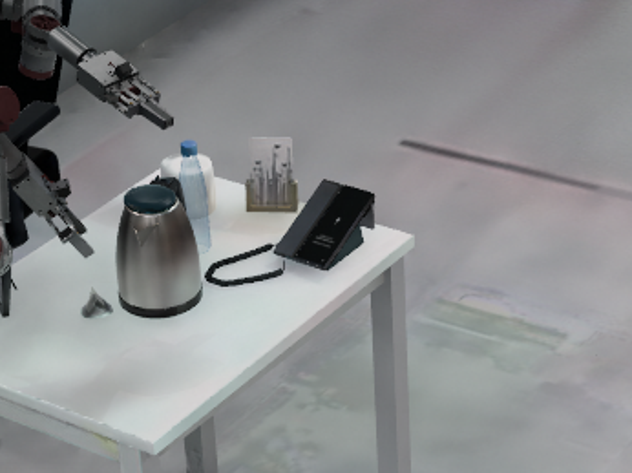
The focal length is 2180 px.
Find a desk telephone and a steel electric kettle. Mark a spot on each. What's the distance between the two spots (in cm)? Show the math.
Desk telephone: pixel (333, 227), depth ~ 414.8 cm
Steel electric kettle: pixel (145, 256), depth ~ 394.2 cm
Difference in the image plane ~ 34.3 cm
Depth difference = 414.8 - 394.2 = 20.6 cm
Straight-line distance = sqrt(difference in the image plane**2 + depth difference**2) = sqrt(34.3**2 + 20.6**2) = 40.0 cm
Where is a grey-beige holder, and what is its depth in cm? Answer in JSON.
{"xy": [249, 205], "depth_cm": 433.6}
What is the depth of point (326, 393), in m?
5.14
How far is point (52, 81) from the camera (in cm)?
515.2
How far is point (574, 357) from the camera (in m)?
5.23
